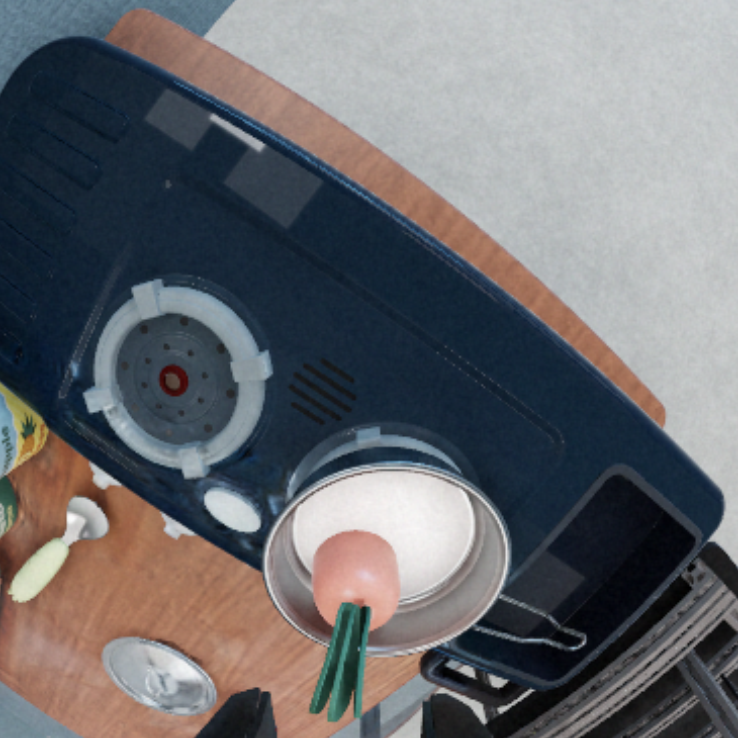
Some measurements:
am i right that the spoon located at (91, 526) is further from camera than the toy stove located at (185, 348)
Answer yes or no. -> yes
What is the distance between the camera and the white stove button located at (229, 508)? -> approx. 0.203 m
Give me the depth of the carrot located at (342, 581). -> approx. 0.166 m
Estimate the distance that separates the point at (185, 518) and the silver pot located at (474, 544). -> approx. 0.137 m
Looking at this photo, what's the depth of the point at (437, 223)? -> approx. 0.218 m
How far off is the point at (251, 552) from whoever took this picture? -> approx. 0.211 m
What's the straight distance from the spoon located at (91, 526) over to the carrot located at (342, 581)? -> approx. 0.191 m
